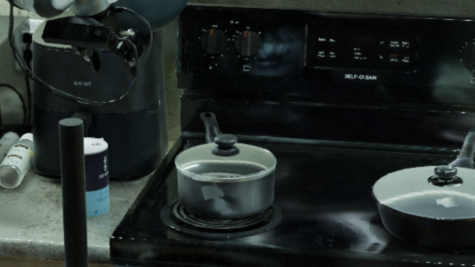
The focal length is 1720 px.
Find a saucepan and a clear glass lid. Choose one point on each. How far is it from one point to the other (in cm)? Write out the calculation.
Saucepan: pixel (218, 199), depth ≈ 318.0 cm
Clear glass lid: pixel (206, 155), depth ≈ 322.3 cm
Gap in the image plane ≈ 8.3 cm
Depth gap = 322.3 - 318.0 = 4.3 cm
Distance = √(gap in the image plane² + depth gap²) = √(8.3² + 4.3²) = 9.3 cm
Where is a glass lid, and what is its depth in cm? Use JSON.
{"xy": [415, 186], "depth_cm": 311.2}
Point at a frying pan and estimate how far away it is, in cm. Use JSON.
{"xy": [439, 234], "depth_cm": 303.8}
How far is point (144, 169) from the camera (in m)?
3.557
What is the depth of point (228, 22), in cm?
355.0
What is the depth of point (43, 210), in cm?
342.9
